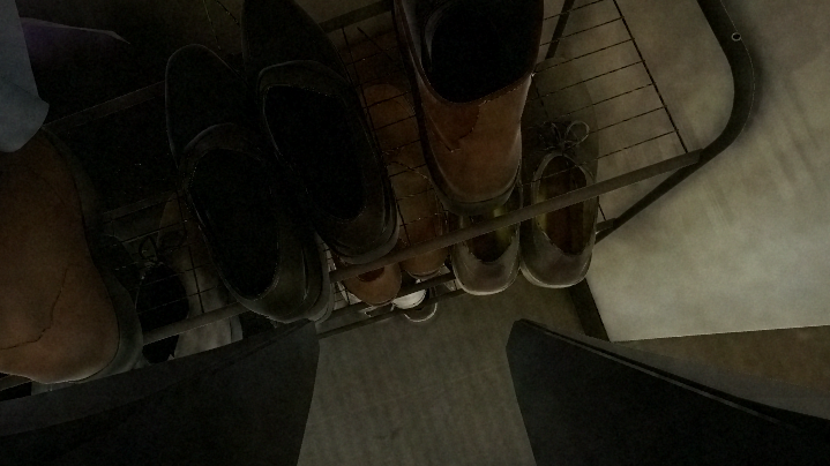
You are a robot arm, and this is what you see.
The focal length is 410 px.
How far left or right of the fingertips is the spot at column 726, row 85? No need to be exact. I'd say 0.29 meters to the right.
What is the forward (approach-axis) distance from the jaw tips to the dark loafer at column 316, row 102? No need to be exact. 0.37 meters in the pointing direction.
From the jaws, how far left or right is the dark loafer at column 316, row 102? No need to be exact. 0.08 meters to the left, roughly.
